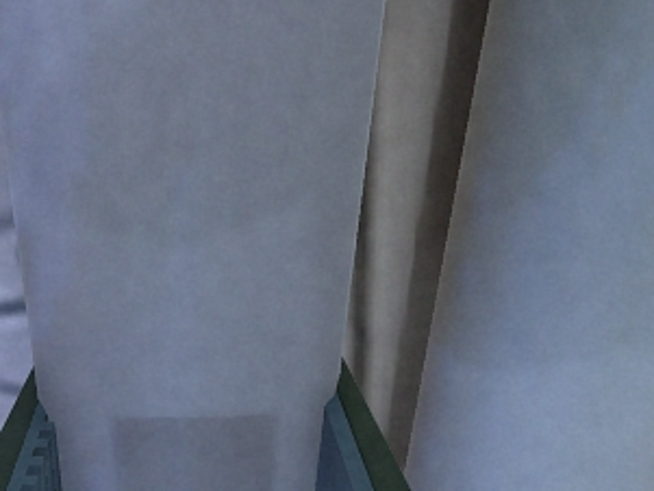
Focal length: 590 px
From this vantage point, how far off is pixel x=292, y=455? Reply in plain English. 10.5 cm, roughly.
From where the camera sits, does pixel x=33, y=57 lie nearer than pixel x=481, y=137? Answer yes or no. Yes
Report the point-to-point distance between pixel x=481, y=137 and pixel x=33, y=57. Reply in plain English. Close to 8.5 cm.
Depth to pixel x=229, y=418, please. Reply in plain English. Maybe 9.3 cm.
